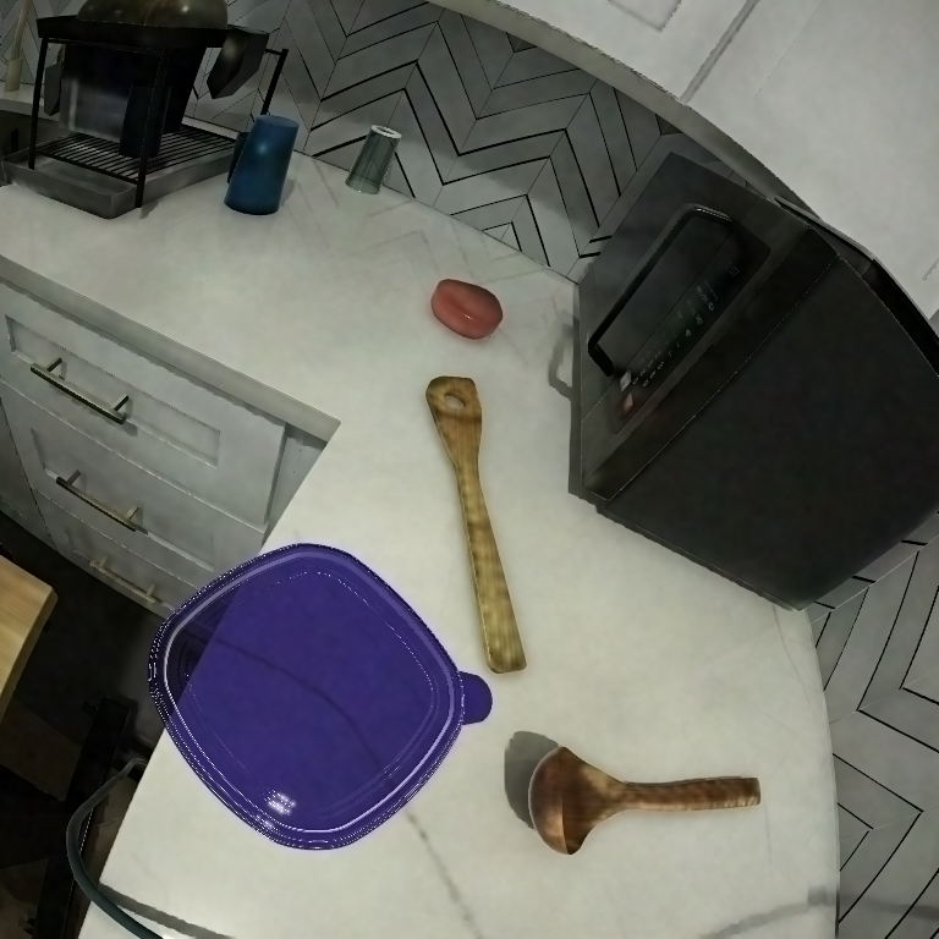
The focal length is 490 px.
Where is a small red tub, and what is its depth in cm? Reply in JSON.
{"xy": [452, 309], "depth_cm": 54.6}
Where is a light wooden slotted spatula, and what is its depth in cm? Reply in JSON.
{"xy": [454, 430], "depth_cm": 43.7}
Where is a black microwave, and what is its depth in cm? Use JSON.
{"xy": [767, 434], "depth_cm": 35.7}
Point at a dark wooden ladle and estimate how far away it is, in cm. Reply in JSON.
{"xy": [569, 811], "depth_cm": 25.6}
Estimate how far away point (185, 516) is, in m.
0.57
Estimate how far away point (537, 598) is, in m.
0.37
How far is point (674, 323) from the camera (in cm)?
38.8
